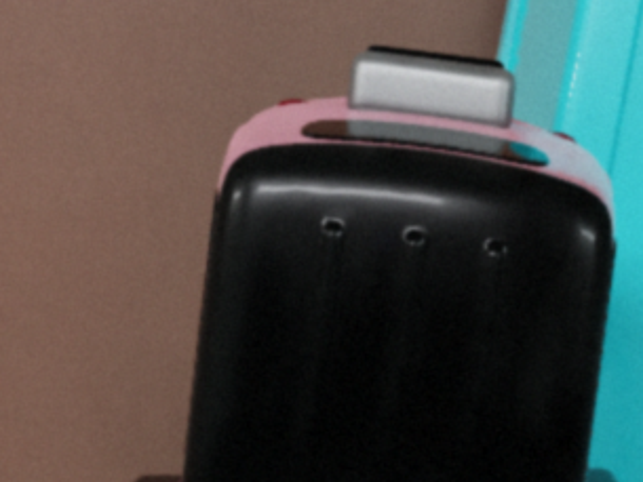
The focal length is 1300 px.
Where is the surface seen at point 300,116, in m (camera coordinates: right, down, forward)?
(-0.002, -0.014, 0.145)

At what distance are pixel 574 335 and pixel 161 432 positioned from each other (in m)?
0.244

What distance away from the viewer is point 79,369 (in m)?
0.358

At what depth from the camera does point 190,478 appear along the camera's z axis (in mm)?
132

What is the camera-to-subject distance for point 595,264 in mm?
127

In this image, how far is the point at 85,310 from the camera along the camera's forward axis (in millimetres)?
357

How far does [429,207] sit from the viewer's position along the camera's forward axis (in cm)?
12.7

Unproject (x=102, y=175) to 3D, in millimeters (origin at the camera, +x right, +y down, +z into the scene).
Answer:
(-59, -18, 355)

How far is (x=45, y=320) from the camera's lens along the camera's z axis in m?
0.358

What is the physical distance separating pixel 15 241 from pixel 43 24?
0.193ft

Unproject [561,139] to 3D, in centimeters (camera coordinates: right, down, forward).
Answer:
(2.8, -1.2, 14.9)

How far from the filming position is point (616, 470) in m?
0.244

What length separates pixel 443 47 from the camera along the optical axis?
1.135ft

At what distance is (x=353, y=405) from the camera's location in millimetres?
128
